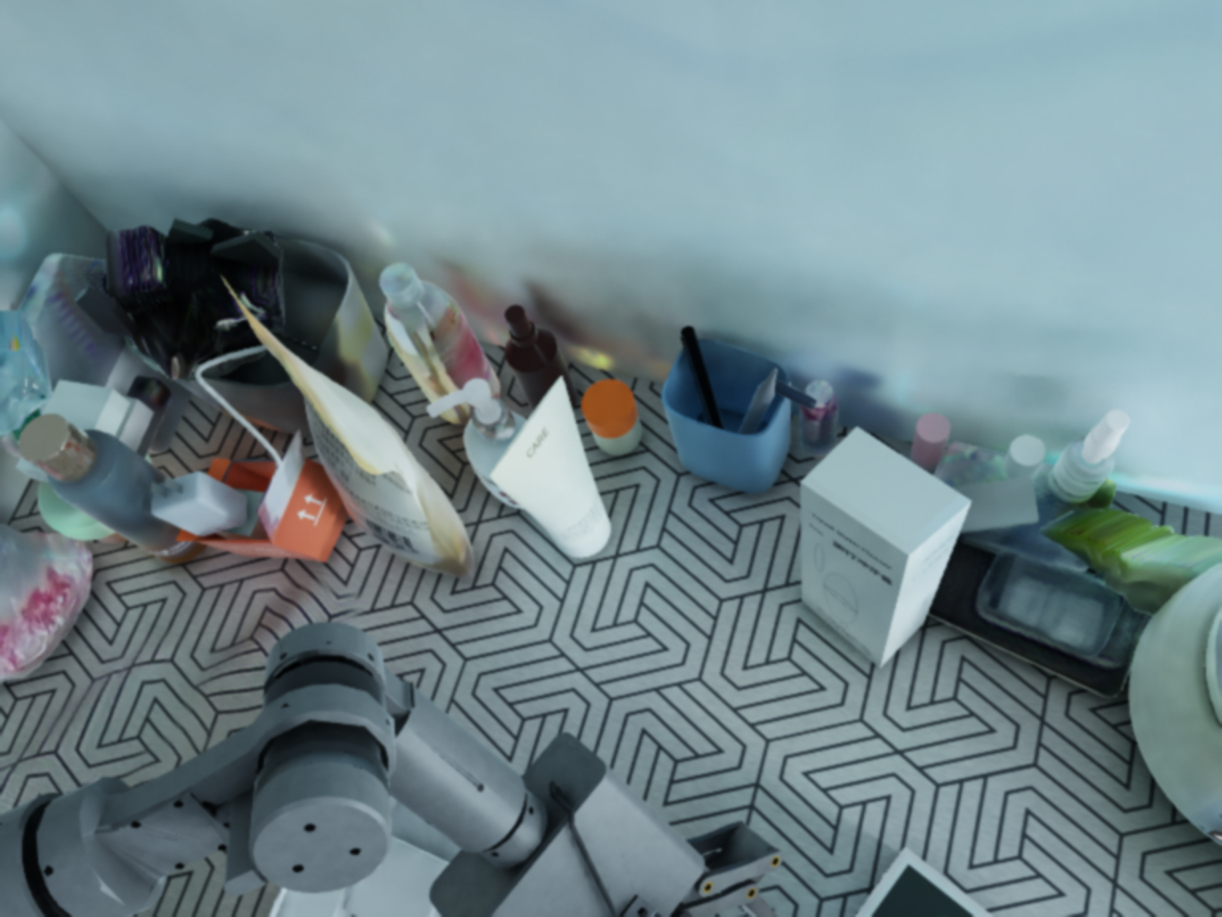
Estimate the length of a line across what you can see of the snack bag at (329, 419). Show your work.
True span: about 24.2 cm
Edge pixels: (234, 298), (454, 576)
Span in pixels = sqrt((454 - 234)^2 + (576 - 298)^2) = 355 px
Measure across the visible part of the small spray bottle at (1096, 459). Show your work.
True span: about 3.0 cm
Edge pixels: (1072, 440), (1112, 471)
Span in pixels = sqrt((1112 - 1072)^2 + (471 - 440)^2) = 51 px
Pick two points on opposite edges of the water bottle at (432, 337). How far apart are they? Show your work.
True span: about 5.2 cm
Edge pixels: (399, 356), (465, 319)
Span in pixels = sqrt((465 - 399)^2 + (356 - 319)^2) = 76 px
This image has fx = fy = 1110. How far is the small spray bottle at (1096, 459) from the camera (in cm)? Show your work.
Depth = focal length * true span / span in pixels = 1110 * 3.0 / 51 = 65.3 cm
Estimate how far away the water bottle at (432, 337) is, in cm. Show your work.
Depth = focal length * true span / span in pixels = 1110 * 5.2 / 76 = 75.9 cm
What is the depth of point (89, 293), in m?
0.75
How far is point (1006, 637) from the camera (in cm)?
71.7
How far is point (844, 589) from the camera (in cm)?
65.9
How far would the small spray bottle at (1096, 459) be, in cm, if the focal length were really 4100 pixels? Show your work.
Depth = focal length * true span / span in pixels = 4100 * 3.0 / 51 = 241.2 cm
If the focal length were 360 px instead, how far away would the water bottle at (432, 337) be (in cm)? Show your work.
Depth = focal length * true span / span in pixels = 360 * 5.2 / 76 = 24.6 cm
